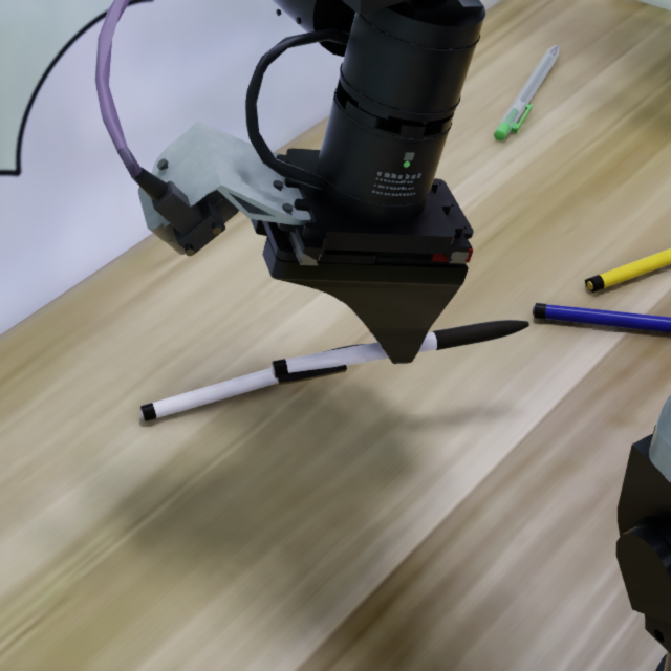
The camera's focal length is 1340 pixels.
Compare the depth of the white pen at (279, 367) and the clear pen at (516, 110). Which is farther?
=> It's the clear pen.
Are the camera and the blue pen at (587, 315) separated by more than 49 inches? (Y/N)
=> N
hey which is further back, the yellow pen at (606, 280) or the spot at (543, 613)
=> The yellow pen at (606, 280), I'd say.
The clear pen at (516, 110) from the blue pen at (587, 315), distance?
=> 9.8 inches or so.
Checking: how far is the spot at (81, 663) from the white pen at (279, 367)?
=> I'd say 7.2 inches.
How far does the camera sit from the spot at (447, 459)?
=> 29.3 inches from the camera.
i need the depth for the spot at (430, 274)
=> It's 26.1 inches away.
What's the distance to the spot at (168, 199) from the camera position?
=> Approximately 23.9 inches.
